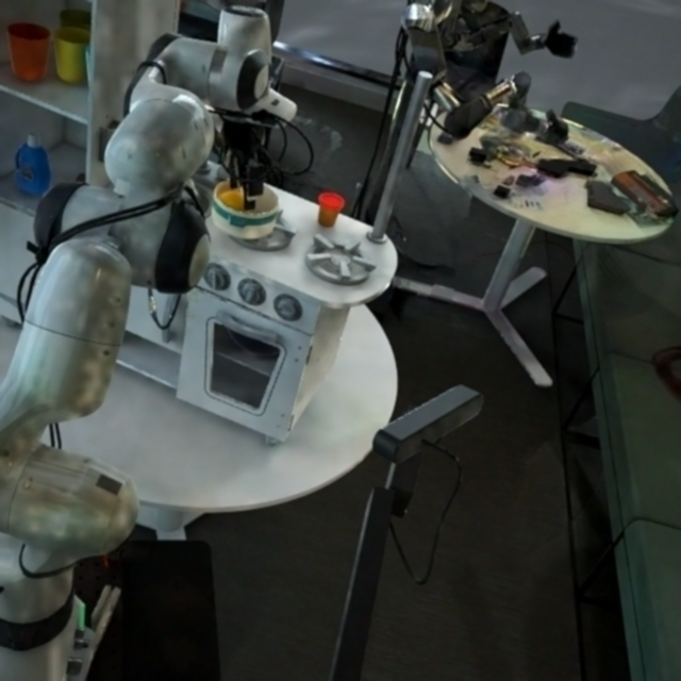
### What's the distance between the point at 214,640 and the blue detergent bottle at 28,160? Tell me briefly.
I get 3.3 feet.

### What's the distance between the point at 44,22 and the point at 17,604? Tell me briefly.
I get 3.8 feet.

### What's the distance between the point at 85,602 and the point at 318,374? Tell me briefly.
I get 2.4 feet.

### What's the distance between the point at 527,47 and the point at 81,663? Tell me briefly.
I get 8.8 feet.

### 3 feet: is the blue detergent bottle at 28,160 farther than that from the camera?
Yes

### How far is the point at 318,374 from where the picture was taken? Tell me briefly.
I'd say 6.0 feet.

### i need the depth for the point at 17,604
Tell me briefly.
It's about 3.4 feet away.

